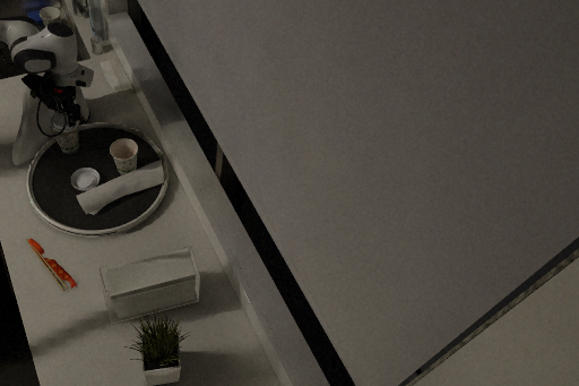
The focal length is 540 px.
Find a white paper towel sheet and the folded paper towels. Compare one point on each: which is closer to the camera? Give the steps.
White paper towel sheet: at (153, 178), depth ~ 181.6 cm
Folded paper towels: at (147, 272), depth ~ 148.1 cm
Depths: 148.1 < 181.6
Answer: folded paper towels
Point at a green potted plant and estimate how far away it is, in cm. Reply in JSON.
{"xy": [160, 354], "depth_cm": 136.3}
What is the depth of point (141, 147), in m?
1.918
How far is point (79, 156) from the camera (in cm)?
186.5
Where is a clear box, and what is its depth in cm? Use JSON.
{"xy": [121, 314], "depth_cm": 153.4}
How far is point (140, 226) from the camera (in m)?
1.762
